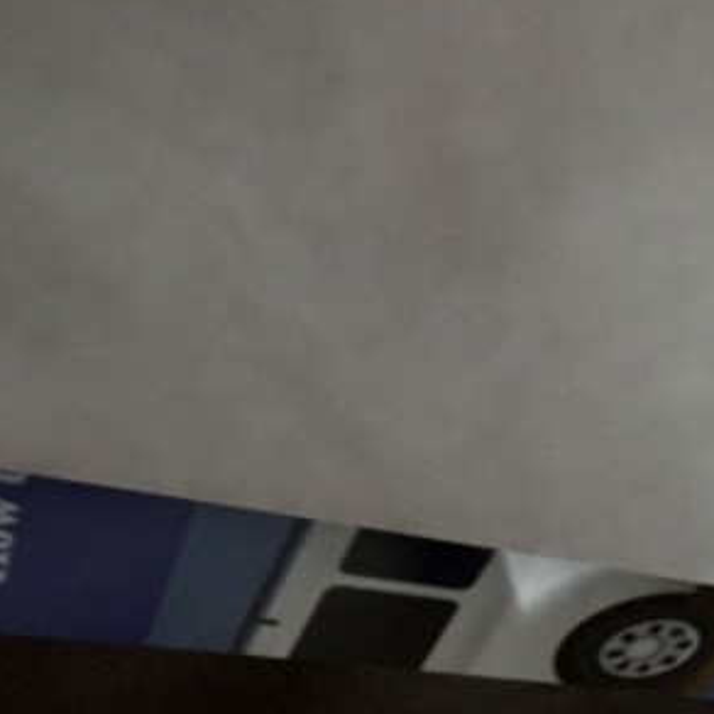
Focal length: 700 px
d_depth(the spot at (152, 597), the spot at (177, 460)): 2.2 centimeters
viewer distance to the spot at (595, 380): 6.6 centimeters
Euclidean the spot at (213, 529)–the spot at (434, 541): 2.7 centimeters
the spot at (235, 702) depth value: 19.1 centimeters
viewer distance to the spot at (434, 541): 9.2 centimeters
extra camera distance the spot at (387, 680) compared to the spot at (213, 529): 9.1 centimeters
